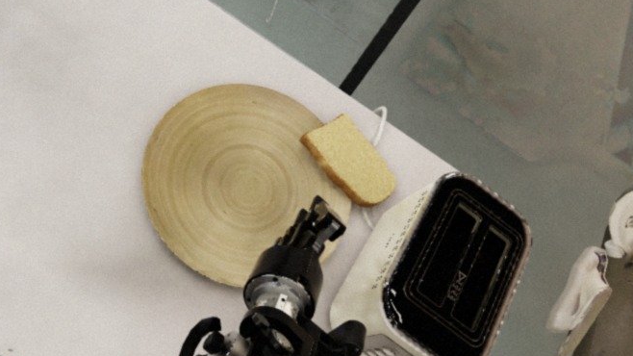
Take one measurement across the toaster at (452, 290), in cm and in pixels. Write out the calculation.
Real span ≈ 21.0 cm
Edge pixels: (366, 241), (503, 319)
Span in pixels = √((503 − 366)² + (319 − 241)²) = 158 px
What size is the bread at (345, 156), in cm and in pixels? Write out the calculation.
Real span ≈ 14.5 cm
Edge pixels: (321, 126), (382, 201)
Span in pixels = √((382 − 321)² + (201 − 126)²) = 97 px
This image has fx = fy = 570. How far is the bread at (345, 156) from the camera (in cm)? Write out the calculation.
Distance from the camera = focal length × real span ÷ span in pixels = 570 × 14.5 ÷ 97 = 85.2 cm
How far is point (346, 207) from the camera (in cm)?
83.0
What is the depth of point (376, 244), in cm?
77.4
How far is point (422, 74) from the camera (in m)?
1.979
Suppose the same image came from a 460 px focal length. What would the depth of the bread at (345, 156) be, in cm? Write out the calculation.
Distance from the camera = focal length × real span ÷ span in pixels = 460 × 14.5 ÷ 97 = 68.8 cm
